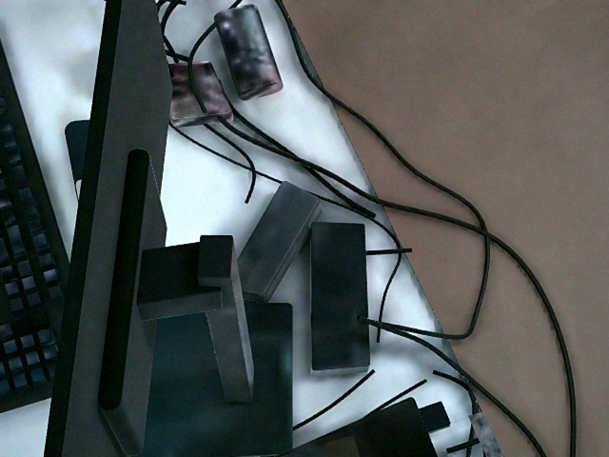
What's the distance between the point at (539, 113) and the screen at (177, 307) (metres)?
Roughly 0.55 m.

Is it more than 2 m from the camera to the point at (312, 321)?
No.

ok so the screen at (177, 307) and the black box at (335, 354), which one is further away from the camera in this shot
The black box.

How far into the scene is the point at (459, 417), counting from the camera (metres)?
Roughly 1.44 m.

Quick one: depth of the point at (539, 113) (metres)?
Roughly 1.56 m.

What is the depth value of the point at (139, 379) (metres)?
Roughly 1.19 m.

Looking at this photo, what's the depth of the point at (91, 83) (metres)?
Roughly 1.59 m.

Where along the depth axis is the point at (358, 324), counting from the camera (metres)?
Roughly 1.45 m.

